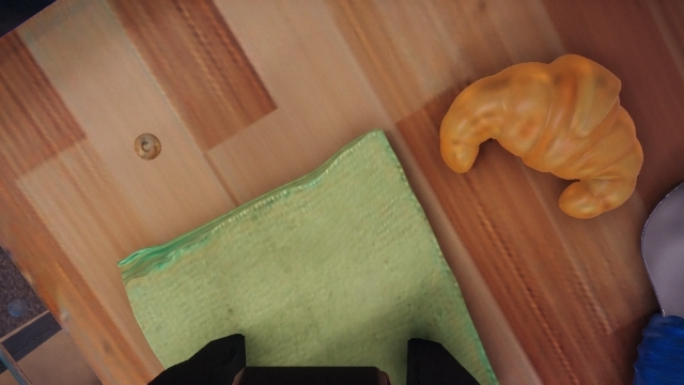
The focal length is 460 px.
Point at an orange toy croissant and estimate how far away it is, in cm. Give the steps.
Position in the image: (597, 144)
Edges: (461, 92), (642, 161)
Span in pixels = √((642 − 461)² + (161 − 92)²) = 194 px
True span ≈ 5.7 cm
Distance from the camera = focal length × true span / span in pixels = 460 × 5.7 / 194 = 13.5 cm
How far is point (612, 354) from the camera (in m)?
0.164
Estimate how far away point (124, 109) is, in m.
0.151
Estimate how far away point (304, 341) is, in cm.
15.5
